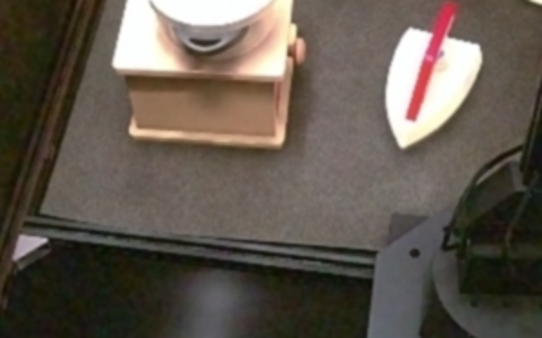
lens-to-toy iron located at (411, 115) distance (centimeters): 84.6
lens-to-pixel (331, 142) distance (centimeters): 86.8
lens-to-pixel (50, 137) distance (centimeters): 85.4
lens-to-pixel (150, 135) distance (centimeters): 86.5
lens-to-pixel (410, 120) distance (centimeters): 84.8
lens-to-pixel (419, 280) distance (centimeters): 75.5
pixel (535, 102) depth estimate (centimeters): 56.2
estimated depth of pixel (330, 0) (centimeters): 96.6
